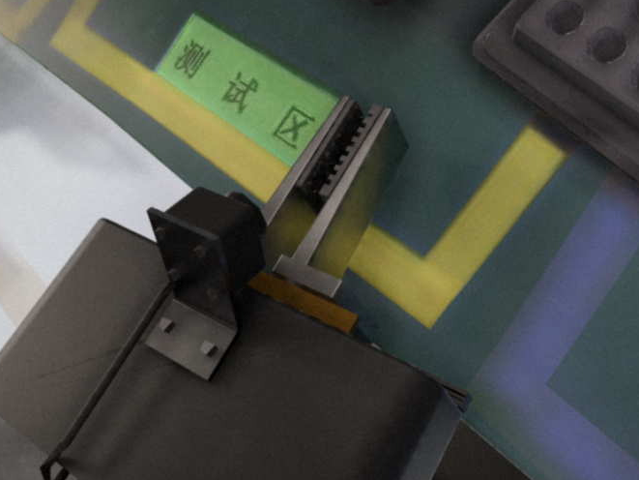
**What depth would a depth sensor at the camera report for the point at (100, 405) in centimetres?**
22.9 cm

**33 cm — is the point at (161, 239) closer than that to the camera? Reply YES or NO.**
YES

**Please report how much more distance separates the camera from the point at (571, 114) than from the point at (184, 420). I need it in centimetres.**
3.6 cm

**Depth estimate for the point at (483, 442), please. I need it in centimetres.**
95.0 cm

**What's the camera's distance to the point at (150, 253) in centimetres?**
25.1 cm

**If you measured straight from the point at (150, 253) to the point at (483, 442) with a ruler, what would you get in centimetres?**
78.7 cm

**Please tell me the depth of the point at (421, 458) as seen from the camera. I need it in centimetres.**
20.5 cm

